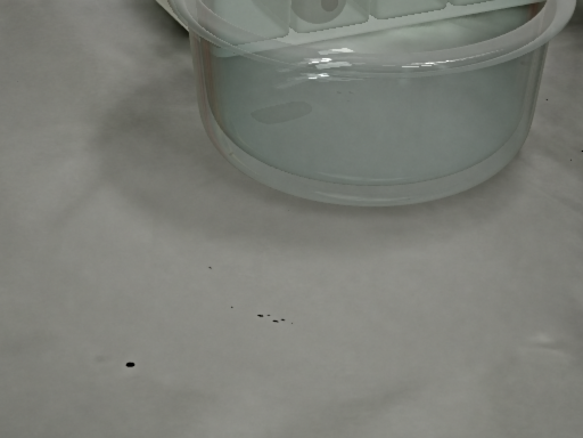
Relative to the camera, is the spot at pixel 202,148 farther off than the spot at pixel 473,332?
(1) Yes (2) No
(1)
Let me know the depth of the spot at pixel 92,315.
(1) 0.505 m (2) 0.887 m
(1)
The spot at pixel 519,349 closer than the spot at pixel 164,148?
(1) Yes (2) No
(1)
From the camera, how far is the spot at pixel 259,337?
(1) 1.079 m (2) 0.500 m
(2)
